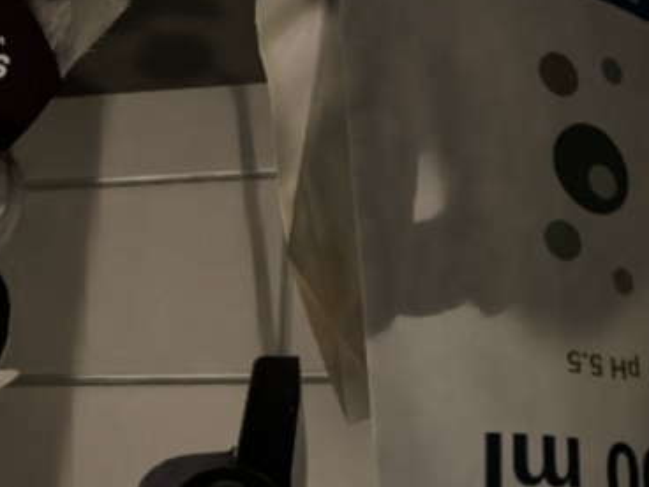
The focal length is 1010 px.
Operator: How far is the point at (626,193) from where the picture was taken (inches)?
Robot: The camera is 7.0 inches from the point at (626,193).
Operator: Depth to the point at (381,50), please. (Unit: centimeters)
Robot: 17.7 centimeters.
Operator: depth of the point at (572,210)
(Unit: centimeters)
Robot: Approximately 17.0 centimeters.
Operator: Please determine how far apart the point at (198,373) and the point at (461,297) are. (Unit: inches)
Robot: Around 7.8 inches.
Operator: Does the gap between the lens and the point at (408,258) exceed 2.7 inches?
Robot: yes
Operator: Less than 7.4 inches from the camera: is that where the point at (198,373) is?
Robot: no
